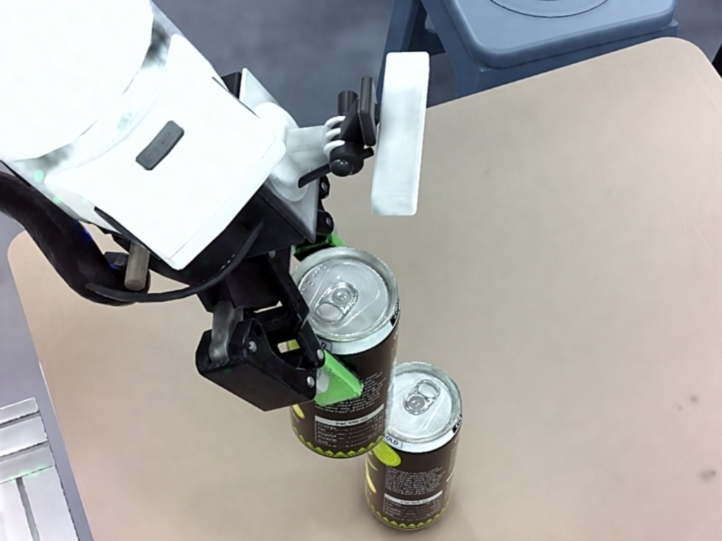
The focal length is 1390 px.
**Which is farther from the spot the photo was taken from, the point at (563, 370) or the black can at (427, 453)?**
the point at (563, 370)

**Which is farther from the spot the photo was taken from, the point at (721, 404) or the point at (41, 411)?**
the point at (41, 411)

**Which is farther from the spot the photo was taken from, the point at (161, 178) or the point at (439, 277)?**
the point at (439, 277)

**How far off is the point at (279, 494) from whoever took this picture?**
about 37.0 in

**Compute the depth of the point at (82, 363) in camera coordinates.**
about 39.1 in

